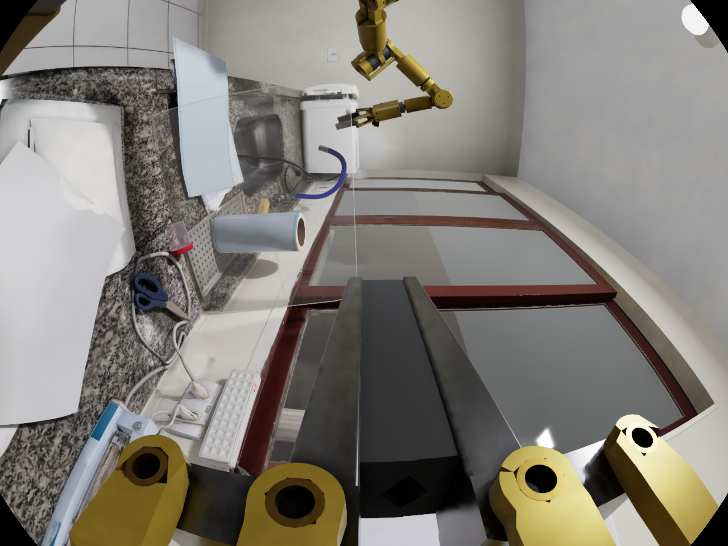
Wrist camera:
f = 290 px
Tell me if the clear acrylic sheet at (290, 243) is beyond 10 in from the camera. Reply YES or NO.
YES
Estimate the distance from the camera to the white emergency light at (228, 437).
14.0 in
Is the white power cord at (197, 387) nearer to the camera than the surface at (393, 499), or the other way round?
The surface at (393, 499)
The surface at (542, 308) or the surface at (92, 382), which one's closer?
The surface at (92, 382)
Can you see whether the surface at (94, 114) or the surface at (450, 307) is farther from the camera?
The surface at (450, 307)
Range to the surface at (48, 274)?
8.5 in
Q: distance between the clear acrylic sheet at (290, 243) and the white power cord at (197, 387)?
13.4 in
